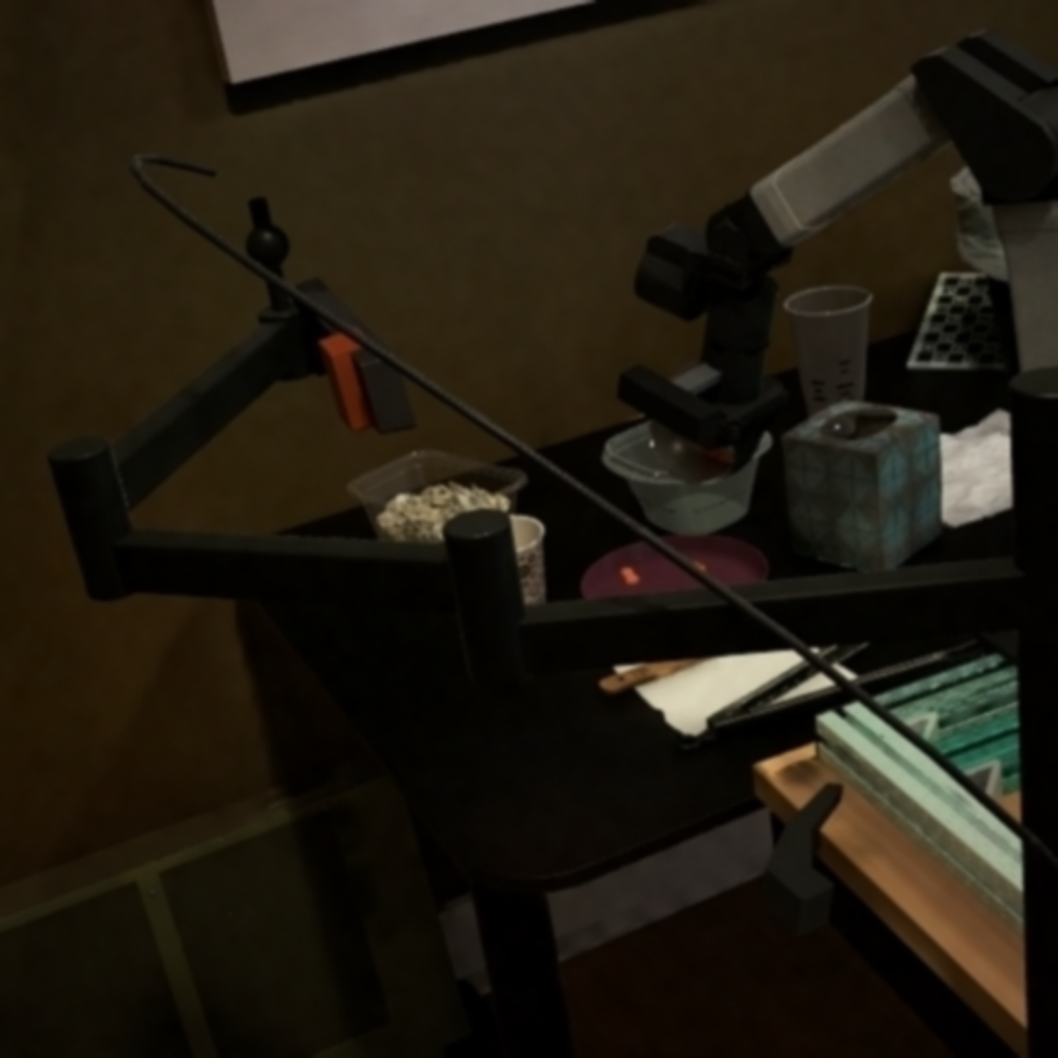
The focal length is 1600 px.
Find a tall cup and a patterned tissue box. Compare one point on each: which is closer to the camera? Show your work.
Tall cup: pixel (825, 360), depth ≈ 181.5 cm
Patterned tissue box: pixel (833, 494), depth ≈ 157.0 cm
Compare the depths: 157.0 < 181.5
Closer to the camera: patterned tissue box
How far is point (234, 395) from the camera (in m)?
0.939
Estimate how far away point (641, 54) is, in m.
1.906
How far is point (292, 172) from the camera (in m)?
1.777
